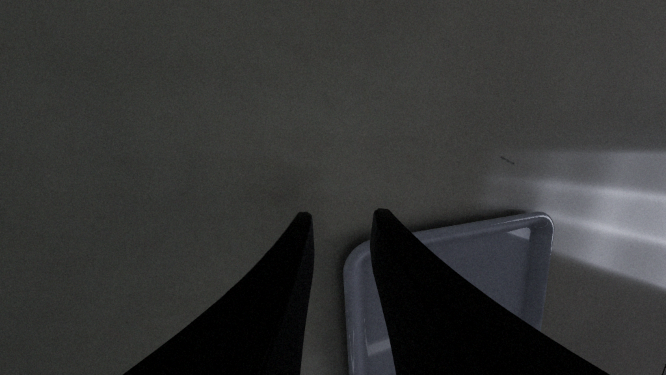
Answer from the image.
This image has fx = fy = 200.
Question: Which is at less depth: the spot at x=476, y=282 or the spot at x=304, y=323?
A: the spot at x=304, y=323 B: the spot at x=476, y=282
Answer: A: the spot at x=304, y=323

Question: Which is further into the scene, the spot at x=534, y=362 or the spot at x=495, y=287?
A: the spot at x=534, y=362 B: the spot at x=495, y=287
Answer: B: the spot at x=495, y=287

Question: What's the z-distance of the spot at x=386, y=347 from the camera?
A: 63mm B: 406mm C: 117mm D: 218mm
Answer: D: 218mm

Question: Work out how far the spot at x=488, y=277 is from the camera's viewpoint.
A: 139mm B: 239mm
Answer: B: 239mm

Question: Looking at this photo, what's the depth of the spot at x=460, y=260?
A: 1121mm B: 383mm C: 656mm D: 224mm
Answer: D: 224mm

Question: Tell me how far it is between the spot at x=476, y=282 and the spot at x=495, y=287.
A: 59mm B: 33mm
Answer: B: 33mm

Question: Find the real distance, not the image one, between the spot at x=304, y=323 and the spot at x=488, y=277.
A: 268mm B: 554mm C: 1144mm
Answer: A: 268mm

